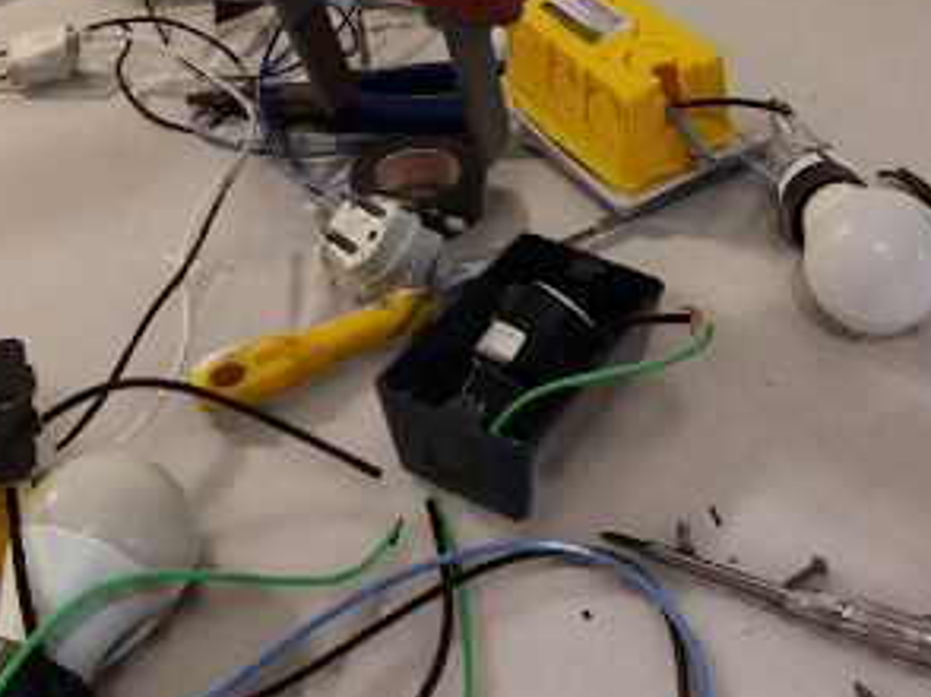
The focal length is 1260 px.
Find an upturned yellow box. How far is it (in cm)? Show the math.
Pixel: (622, 68)
Endpoints: (576, 170), (683, 28)
Span in the image = sqrt((683 - 576)**2 + (170 - 28)**2) = 178 px
Real span ~ 8.3 cm
Distance from the camera = focal length * real span / span in the image = 1260 * 8.3 / 178 = 58.8 cm
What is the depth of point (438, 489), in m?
0.48
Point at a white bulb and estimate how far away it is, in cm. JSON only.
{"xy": [824, 201], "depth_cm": 54.1}
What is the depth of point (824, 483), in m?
0.48
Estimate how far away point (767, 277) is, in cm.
56.5
